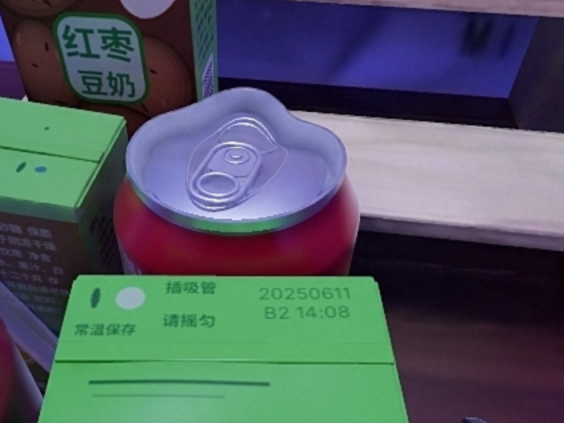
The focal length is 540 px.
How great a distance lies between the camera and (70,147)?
14.6 cm

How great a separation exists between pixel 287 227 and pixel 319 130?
0.116 ft

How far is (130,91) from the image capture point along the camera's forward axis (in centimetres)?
18.2

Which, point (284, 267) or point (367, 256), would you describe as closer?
point (284, 267)

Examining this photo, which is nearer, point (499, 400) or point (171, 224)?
point (171, 224)

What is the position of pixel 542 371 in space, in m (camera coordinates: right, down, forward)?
(0.106, 0.066, 0.225)

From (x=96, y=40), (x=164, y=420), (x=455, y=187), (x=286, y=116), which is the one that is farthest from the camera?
(x=455, y=187)

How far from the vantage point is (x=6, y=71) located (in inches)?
15.31

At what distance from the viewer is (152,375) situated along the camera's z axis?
95 millimetres

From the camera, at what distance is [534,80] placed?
346 millimetres

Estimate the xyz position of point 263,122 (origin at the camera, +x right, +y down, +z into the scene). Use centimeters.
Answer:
(-0.5, -2.5, 15.4)

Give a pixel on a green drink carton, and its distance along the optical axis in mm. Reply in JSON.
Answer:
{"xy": [143, 368], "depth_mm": 96}

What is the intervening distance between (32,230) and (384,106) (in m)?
0.28

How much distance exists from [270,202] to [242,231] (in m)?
0.01

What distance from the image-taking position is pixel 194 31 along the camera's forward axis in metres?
0.17

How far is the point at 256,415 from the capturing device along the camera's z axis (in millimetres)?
91

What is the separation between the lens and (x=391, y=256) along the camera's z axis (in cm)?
26.9

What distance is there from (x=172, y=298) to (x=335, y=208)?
1.76 inches
